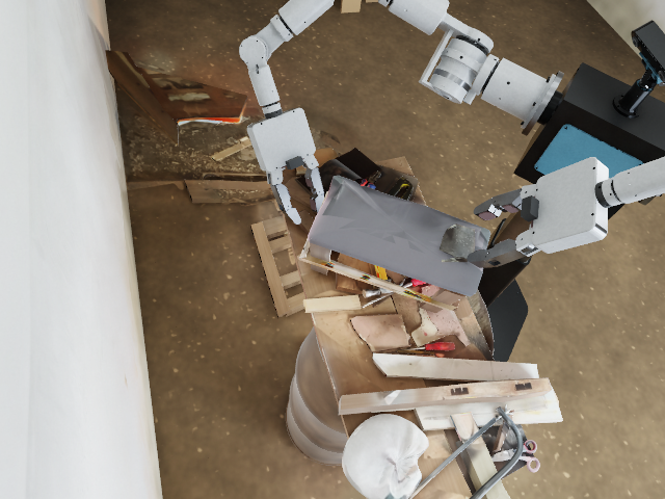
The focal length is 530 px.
<question>camera to the wooden stool at column 362, row 224 distance pls
(A) 56 centimeters (B) 252 centimeters (C) 535 centimeters (D) 119 centimeters</question>
<answer>D</answer>
<question>Please report the distance between the lens and the long plank at column 231, row 193.
(A) 63 centimeters (B) 31 centimeters (C) 129 centimeters (D) 263 centimeters</question>
<answer>D</answer>
<question>Can you measure the wooden stool at column 362, row 224 to the white cloth at column 386, row 463?
(A) 53 centimeters (B) 93 centimeters (C) 30 centimeters (D) 17 centimeters</question>
<answer>A</answer>
<question>What's the as-the-crow-flies distance from the long plank at column 231, row 193 to the long whitish board at column 521, row 370?
(A) 112 centimeters (B) 170 centimeters</question>
<answer>B</answer>
<question>Checking: how far is the spot at column 638, row 390 from the mortised wooden post at column 421, row 399?
(A) 1345 centimeters (B) 343 centimeters (C) 679 centimeters (D) 173 centimeters</question>
<answer>D</answer>
<question>The spot at column 315, row 314 to the spot at column 176, row 185, how far?
(A) 84 centimeters (B) 154 centimeters (C) 25 centimeters (D) 46 centimeters</question>
<answer>B</answer>
<question>Checking: how far is the spot at column 22, row 25 from my camera right now?
(A) 71 centimeters (B) 181 centimeters (C) 44 centimeters (D) 113 centimeters</question>
<answer>D</answer>
<question>How far off is the long whitish board at column 521, row 370 from whoever took this picture?
(A) 354 centimeters (B) 221 centimeters (C) 138 centimeters (D) 86 centimeters</question>
<answer>C</answer>
